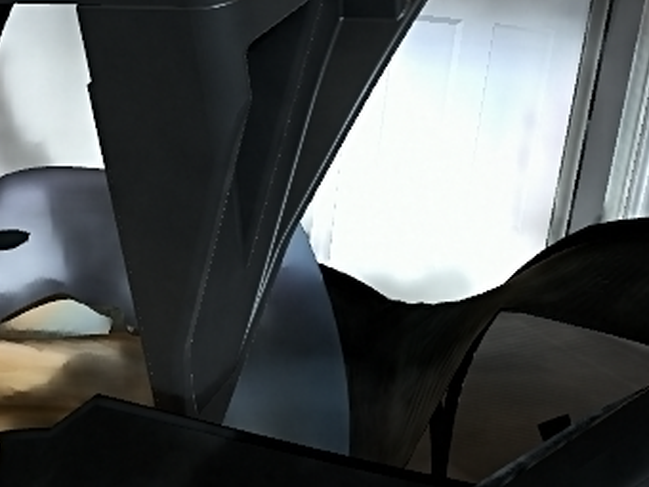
(1) I want to know how far the surface at (397, 434) is from the camera. I need it in millimetres. Leave out the unit.
Solution: 379
(2) Roughly how much farther back than the surface at (623, 468) is the surface at (258, 211)? I need it in millimetres. Leave out the unit.
Solution: 55
(3) What is the distance between the camera and the surface at (354, 342)? I need it in millimetres. Leave out the unit.
Solution: 393
(4) What's the distance to the surface at (314, 96) from the camera position? I need it in millimetres. Leave out the unit.
Solution: 147
